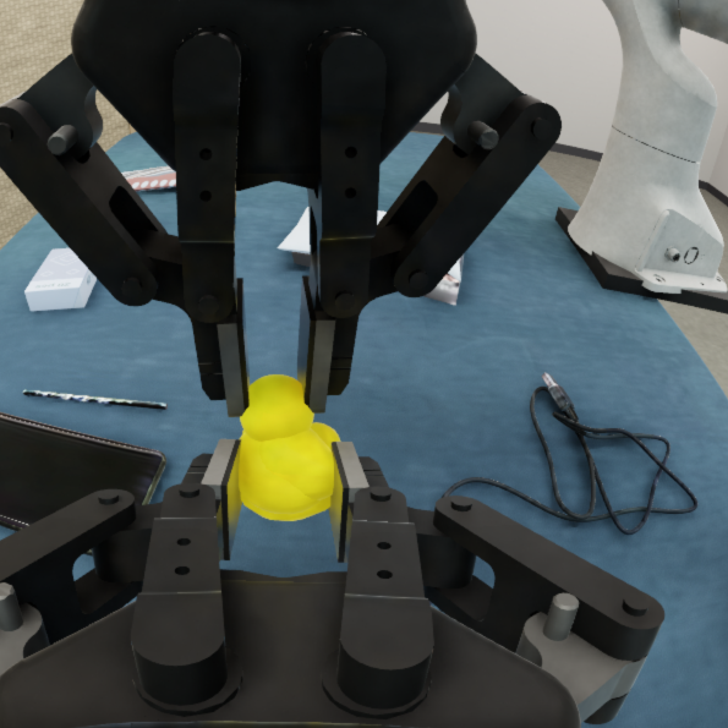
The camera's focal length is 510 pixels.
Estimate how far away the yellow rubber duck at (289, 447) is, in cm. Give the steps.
Physical size ~ 4.3 cm
Edge pixels: (287, 521), (291, 377)
Apparent size = sqrt((291 - 287)**2 + (521 - 377)**2) = 144 px
Depth = focal length * physical size / apparent size = 510 * 4.3 / 144 = 15.2 cm
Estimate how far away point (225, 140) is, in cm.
9.0
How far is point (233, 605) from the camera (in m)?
0.076
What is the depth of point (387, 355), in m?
0.369
